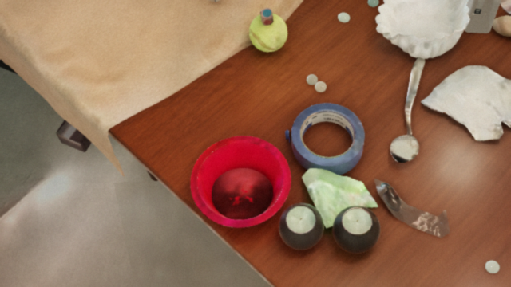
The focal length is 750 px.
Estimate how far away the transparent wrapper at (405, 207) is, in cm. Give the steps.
True span ≈ 10.9 cm
Opposite edges: (379, 195), (449, 228)
Span in the image = sqrt((449 - 379)^2 + (228 - 195)^2) = 77 px
Distance = focal length * true span / span in the image = 750 * 10.9 / 77 = 106.2 cm
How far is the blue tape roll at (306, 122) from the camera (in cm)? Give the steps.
True span ≈ 11.1 cm
Opposite edges: (291, 131), (364, 144)
Span in the image = sqrt((364 - 291)^2 + (144 - 131)^2) = 74 px
Distance = focal length * true span / span in the image = 750 * 11.1 / 74 = 112.5 cm
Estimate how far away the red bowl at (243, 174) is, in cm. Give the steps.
True span ≈ 14.7 cm
Opposite edges: (195, 204), (285, 159)
Span in the image = sqrt((285 - 195)^2 + (204 - 159)^2) = 101 px
Distance = focal length * true span / span in the image = 750 * 14.7 / 101 = 109.2 cm
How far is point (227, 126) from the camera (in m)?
1.188
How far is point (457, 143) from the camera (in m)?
1.156
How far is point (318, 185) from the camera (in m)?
1.105
